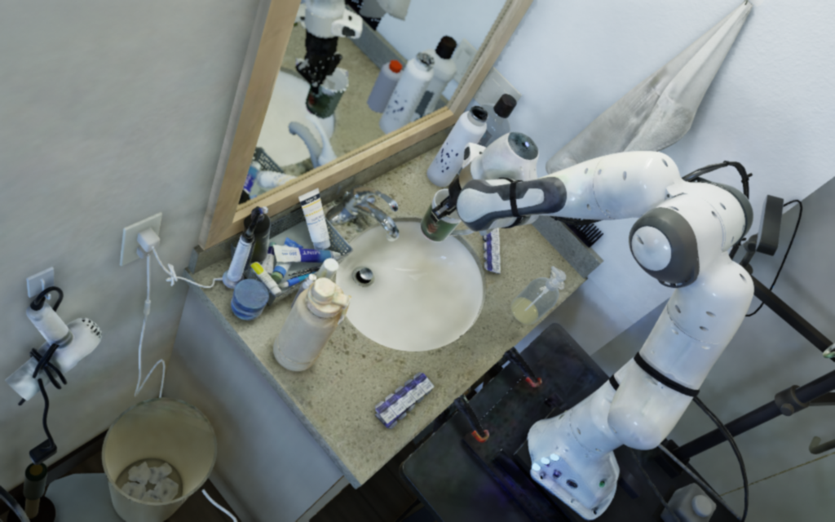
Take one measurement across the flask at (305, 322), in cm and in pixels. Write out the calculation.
Real size ≈ 9.0 cm
Edges: (290, 312), (329, 339)
Size in the image = √((329 - 290)² + (339 - 312)²) = 47 px
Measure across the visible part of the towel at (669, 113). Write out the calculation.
Real size ≈ 14.7 cm
Edges: (643, 80), (685, 133)
Size in the image = √((685 - 643)² + (133 - 80)²) = 68 px
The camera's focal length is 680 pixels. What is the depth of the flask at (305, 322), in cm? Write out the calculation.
Depth = focal length · real size / size in the image = 680 · 9.0 / 47 = 130.2 cm
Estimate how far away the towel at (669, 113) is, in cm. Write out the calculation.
Depth = focal length · real size / size in the image = 680 · 14.7 / 68 = 147.0 cm
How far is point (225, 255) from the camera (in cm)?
145.4
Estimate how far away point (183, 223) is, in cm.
125.6
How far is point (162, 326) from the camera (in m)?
1.579
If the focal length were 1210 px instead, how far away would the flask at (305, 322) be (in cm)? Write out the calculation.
Depth = focal length · real size / size in the image = 1210 · 9.0 / 47 = 231.7 cm
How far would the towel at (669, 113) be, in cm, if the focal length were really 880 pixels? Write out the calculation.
Depth = focal length · real size / size in the image = 880 · 14.7 / 68 = 190.2 cm
